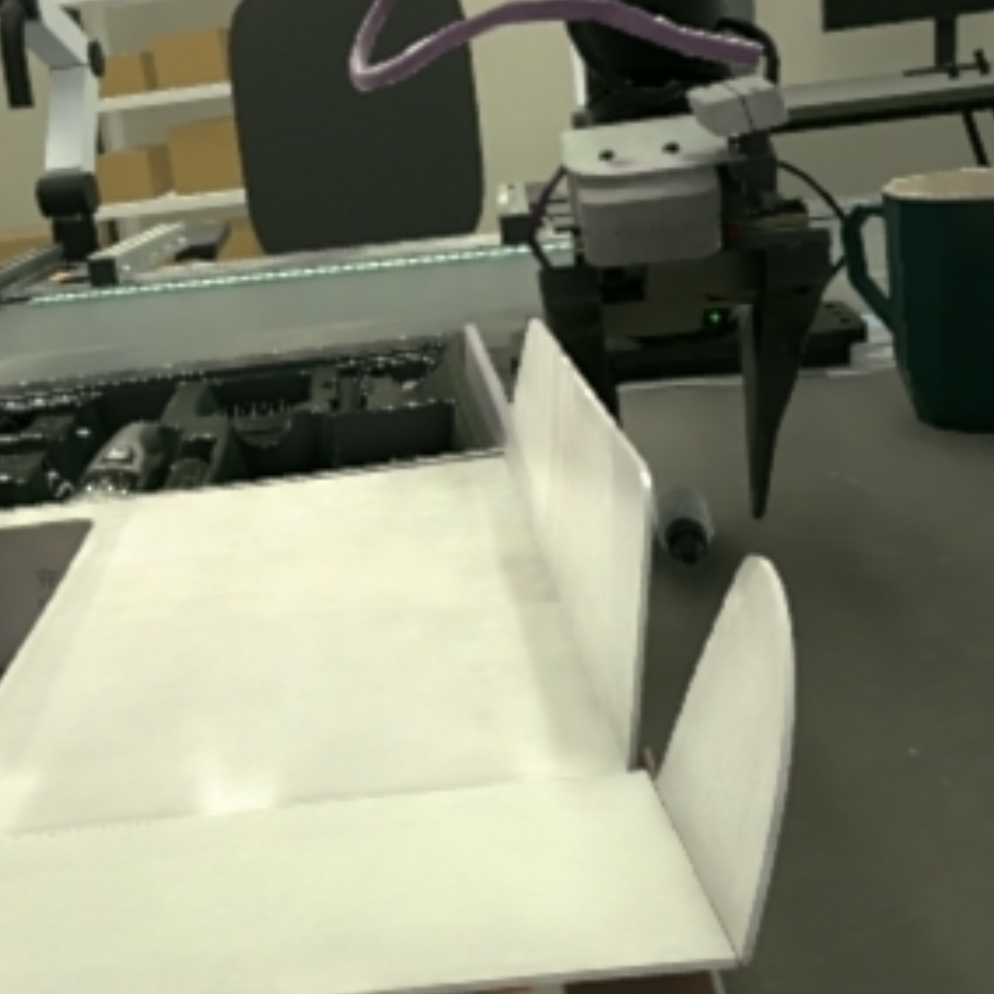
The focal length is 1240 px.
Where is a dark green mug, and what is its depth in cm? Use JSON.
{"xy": [992, 330], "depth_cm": 54.4}
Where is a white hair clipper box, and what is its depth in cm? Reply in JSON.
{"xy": [411, 789], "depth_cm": 24.0}
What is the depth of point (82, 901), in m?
0.215
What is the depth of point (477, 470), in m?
0.424
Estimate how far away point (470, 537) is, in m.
0.364
